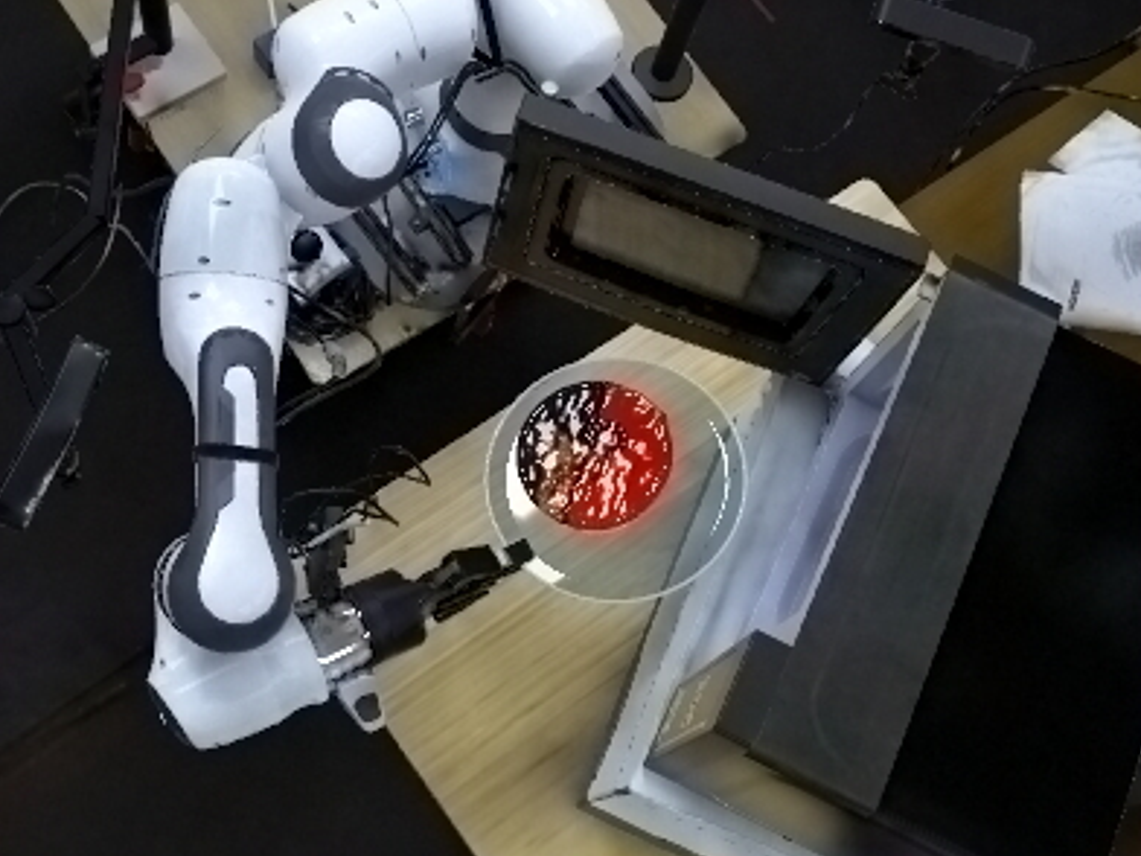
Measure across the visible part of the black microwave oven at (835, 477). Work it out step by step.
Physical size ≈ 48.1 cm
Edges: (703, 797), (931, 250)
Size in pixels = √((931 − 703)² + (797 − 250)²) = 593 px
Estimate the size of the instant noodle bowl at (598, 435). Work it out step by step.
Physical size ≈ 14.0 cm
Edges: (515, 457), (671, 457)
Size in pixels = 671 − 515 = 156 px
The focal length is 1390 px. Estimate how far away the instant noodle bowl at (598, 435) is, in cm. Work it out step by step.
Depth = focal length × physical size / size in pixels = 1390 × 14.0 / 156 = 124.7 cm
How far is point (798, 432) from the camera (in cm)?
133.9
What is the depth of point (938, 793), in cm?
98.9
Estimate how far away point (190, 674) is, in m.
1.16
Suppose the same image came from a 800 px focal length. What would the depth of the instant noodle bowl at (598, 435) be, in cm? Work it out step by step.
Depth = focal length × physical size / size in pixels = 800 × 14.0 / 156 = 71.8 cm
